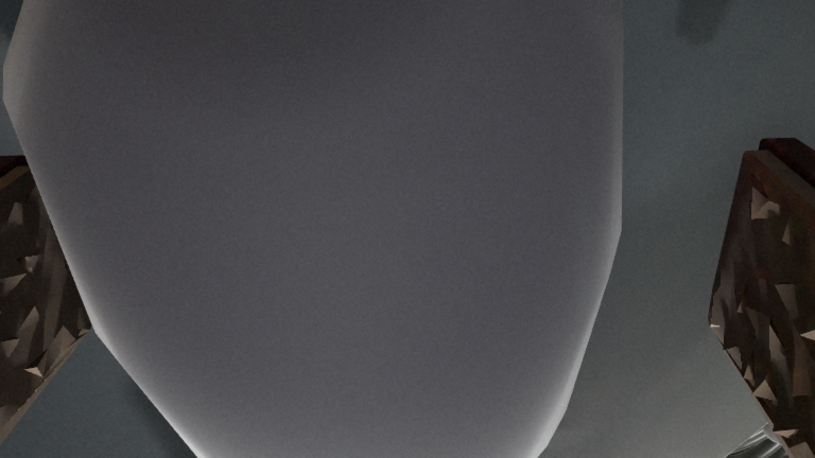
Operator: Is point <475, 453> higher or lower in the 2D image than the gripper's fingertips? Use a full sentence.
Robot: In the 2D image, point <475, 453> appears lower than the gripper's fingertips.
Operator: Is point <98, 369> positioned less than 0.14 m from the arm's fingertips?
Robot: yes
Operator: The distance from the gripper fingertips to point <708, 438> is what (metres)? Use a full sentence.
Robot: The separation between the fingertips and point <708, 438> measures 0.158 m.
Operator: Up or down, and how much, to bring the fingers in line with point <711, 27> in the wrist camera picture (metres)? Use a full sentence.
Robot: Seen from the wrist camera, point <711, 27> sits off the gripper axis vertically, at 0.019 m up.
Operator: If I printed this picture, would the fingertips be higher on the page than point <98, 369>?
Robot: Yes.
